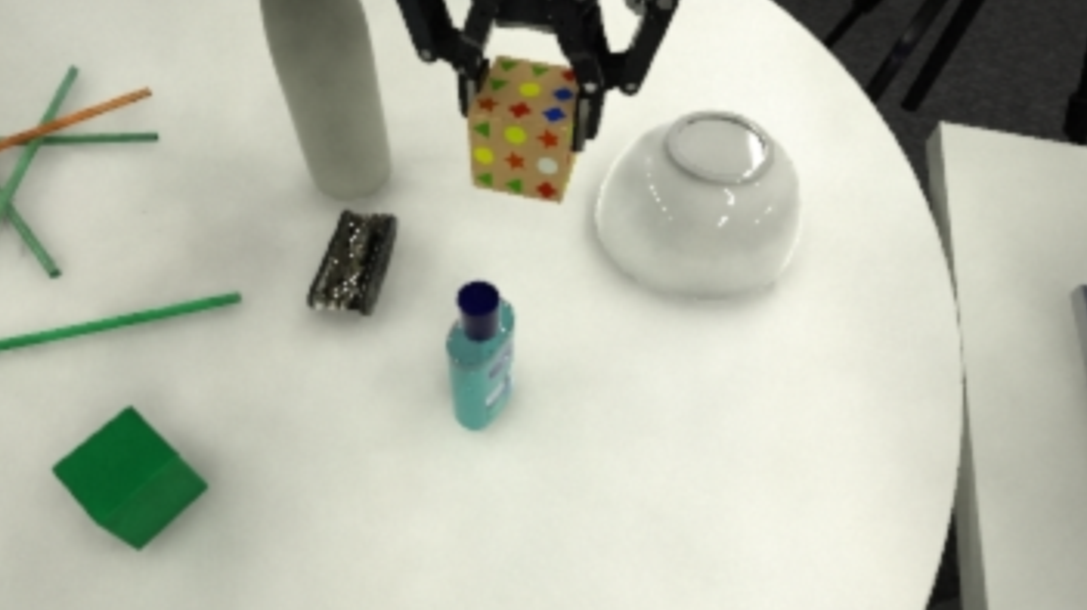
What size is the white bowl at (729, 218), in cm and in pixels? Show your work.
Physical span ≈ 14.1 cm
Edges: (597, 205), (801, 205)
Span in pixels = 801 - 597 = 204 px
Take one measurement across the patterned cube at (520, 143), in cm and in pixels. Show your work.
Physical span ≈ 7.3 cm
Edges: (512, 194), (534, 62)
Span in pixels = sqrt((534 - 512)^2 + (194 - 62)^2) = 134 px
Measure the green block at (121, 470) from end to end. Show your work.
Physical span ≈ 6.6 cm
Edges: (90, 436), (168, 522)
Span in pixels = sqrt((168 - 90)^2 + (522 - 436)^2) = 116 px
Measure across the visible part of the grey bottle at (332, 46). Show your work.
Physical span ≈ 6.8 cm
Edges: (273, 62), (371, 37)
Span in pixels = sqrt((371 - 273)^2 + (62 - 37)^2) = 101 px
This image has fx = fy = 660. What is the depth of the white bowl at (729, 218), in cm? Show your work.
Depth = focal length * physical span / span in pixels = 660 * 14.1 / 204 = 45.6 cm
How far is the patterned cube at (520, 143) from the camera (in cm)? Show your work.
Depth = focal length * physical span / span in pixels = 660 * 7.3 / 134 = 36.0 cm
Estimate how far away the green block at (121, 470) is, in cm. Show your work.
Depth = focal length * physical span / span in pixels = 660 * 6.6 / 116 = 37.6 cm
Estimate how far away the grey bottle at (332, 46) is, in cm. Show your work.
Depth = focal length * physical span / span in pixels = 660 * 6.8 / 101 = 44.4 cm
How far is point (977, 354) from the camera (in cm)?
45.4
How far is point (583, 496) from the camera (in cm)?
39.8
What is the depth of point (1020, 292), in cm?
48.4
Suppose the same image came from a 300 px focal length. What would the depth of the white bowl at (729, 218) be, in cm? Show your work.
Depth = focal length * physical span / span in pixels = 300 * 14.1 / 204 = 20.7 cm
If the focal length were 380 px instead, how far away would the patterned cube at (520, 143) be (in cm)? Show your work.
Depth = focal length * physical span / span in pixels = 380 * 7.3 / 134 = 20.7 cm
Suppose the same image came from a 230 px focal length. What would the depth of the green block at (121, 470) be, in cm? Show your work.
Depth = focal length * physical span / span in pixels = 230 * 6.6 / 116 = 13.1 cm
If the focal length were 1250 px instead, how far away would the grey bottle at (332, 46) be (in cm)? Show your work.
Depth = focal length * physical span / span in pixels = 1250 * 6.8 / 101 = 84.2 cm
